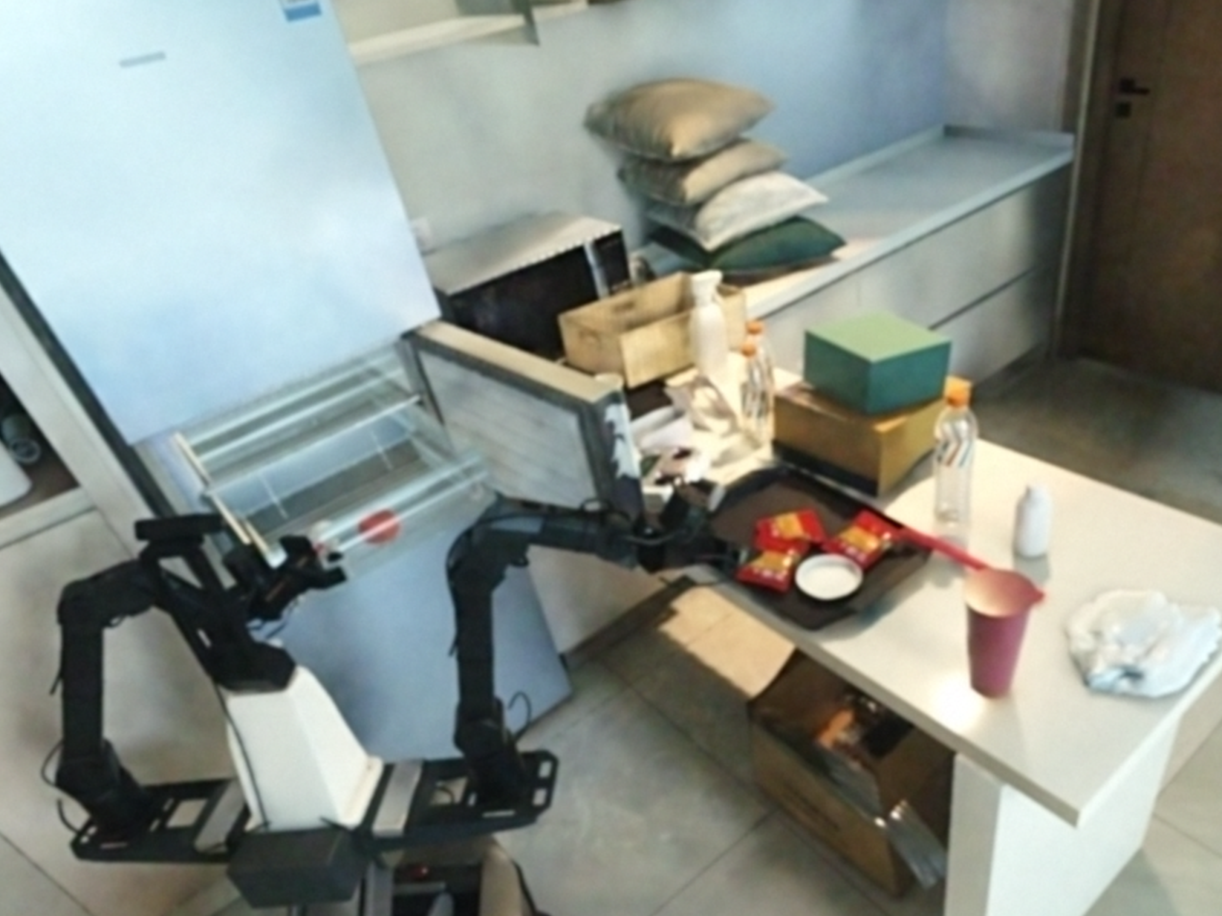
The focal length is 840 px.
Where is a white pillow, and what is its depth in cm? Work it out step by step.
Pixel: (776, 205)
Opposite edges: (676, 230), (813, 190)
Size in pixels = sqrt((813 - 676)**2 + (230 - 190)**2) = 143 px
Actual size ~ 41.3 cm
Distance from the camera = focal length * actual size / size in pixels = 840 * 41.3 / 143 = 242.6 cm
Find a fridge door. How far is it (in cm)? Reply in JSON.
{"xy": [243, 141], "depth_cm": 136.8}
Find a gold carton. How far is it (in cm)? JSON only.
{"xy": [907, 438], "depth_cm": 154.3}
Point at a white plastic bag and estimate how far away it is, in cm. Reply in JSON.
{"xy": [1149, 647], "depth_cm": 115.4}
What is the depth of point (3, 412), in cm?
162.4
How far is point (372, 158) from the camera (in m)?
1.504
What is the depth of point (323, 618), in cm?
180.0
